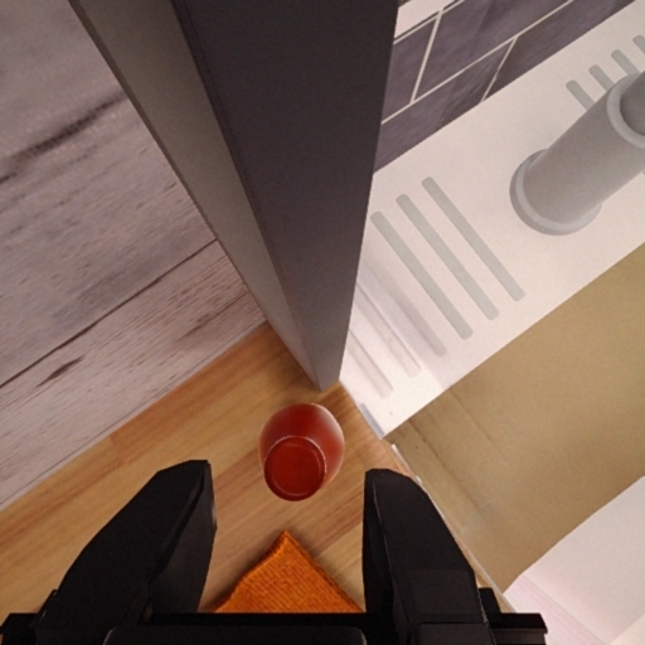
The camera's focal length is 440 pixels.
Test item: indicate whether pixel (260, 568) is located left or right of the gripper. Answer: left
In the approach direction, what's the distance between the fingertips and pixel (260, 568)? Answer: approximately 2.2 inches
By how much should the gripper move forward to bring its tips level with pixel (277, 601)? Answer: approximately 2.0 inches
Pixel (353, 518) sits on which side of the fingers, left or right? Answer: right
Which side would I find pixel (277, 601) on relative to my fingers, left or right? Answer: left
How far does pixel (353, 518) lie from the point of view of this shot? Answer: approximately 8.4 inches
Please report the up or down distance, in the wrist camera image, between the gripper's pointing line and pixel (353, 518). Answer: down 3.1 inches
